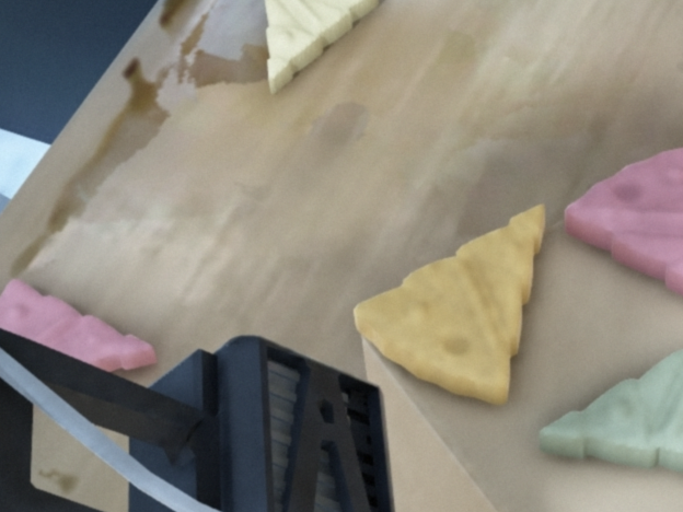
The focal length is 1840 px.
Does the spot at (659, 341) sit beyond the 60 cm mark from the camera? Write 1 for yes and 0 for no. 0
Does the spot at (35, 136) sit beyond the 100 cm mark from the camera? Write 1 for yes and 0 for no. 1
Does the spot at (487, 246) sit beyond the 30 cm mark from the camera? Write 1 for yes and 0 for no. 1
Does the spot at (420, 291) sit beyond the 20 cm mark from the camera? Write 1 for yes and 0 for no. 1
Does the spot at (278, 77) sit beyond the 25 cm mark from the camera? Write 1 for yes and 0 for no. 1
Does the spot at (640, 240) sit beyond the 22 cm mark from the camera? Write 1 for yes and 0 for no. 1
